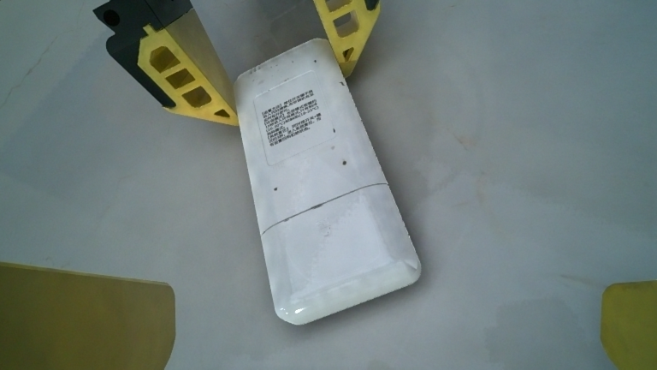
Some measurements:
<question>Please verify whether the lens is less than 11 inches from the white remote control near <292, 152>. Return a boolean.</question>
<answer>true</answer>
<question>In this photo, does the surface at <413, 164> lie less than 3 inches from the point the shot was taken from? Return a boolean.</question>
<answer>false</answer>
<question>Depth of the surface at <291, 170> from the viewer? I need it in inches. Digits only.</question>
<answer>6.5</answer>
